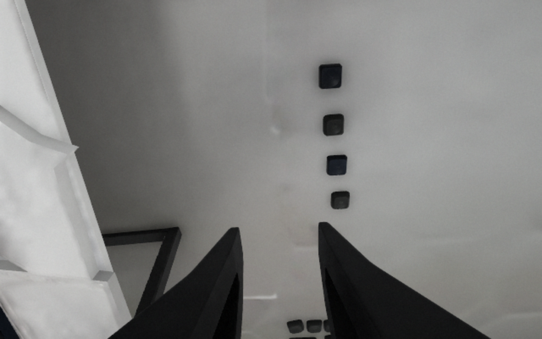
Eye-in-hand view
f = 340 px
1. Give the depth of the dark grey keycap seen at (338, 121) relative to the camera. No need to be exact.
Roughly 28 cm from the viewpoint.
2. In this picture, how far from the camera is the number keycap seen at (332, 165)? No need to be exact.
Around 30 cm.
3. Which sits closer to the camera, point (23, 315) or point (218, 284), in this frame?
Pretty sure it's point (218, 284).
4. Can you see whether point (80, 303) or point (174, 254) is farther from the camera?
I'd go with point (174, 254).
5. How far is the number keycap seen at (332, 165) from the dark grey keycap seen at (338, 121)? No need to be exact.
I'd say 4 cm.
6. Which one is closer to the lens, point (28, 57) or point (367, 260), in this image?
Point (367, 260) is closest.
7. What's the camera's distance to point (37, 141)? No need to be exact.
That's 13 cm.
